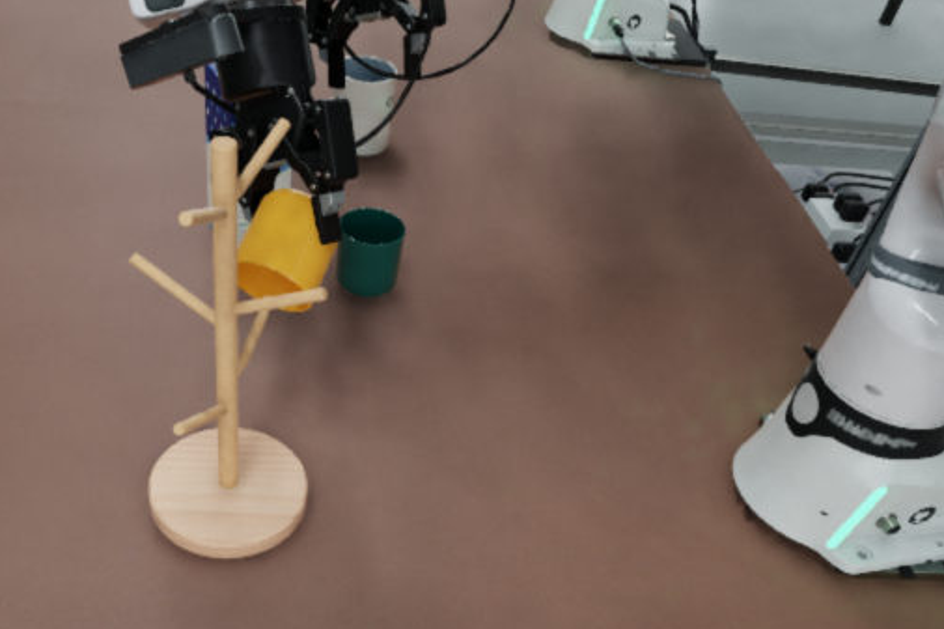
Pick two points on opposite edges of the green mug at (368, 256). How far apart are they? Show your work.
Real span: about 10.0 cm
Endpoints: (364, 298), (374, 209)
Span in the image = sqrt((374 - 364)^2 + (298 - 209)^2) = 90 px
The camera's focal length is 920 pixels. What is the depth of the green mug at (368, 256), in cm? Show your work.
Depth = focal length * real span / span in the image = 920 * 10.0 / 90 = 102.2 cm
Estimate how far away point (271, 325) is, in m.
0.97
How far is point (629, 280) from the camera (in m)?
1.09
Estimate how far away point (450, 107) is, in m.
1.36
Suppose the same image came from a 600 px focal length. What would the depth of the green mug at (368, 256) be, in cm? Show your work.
Depth = focal length * real span / span in the image = 600 * 10.0 / 90 = 66.7 cm
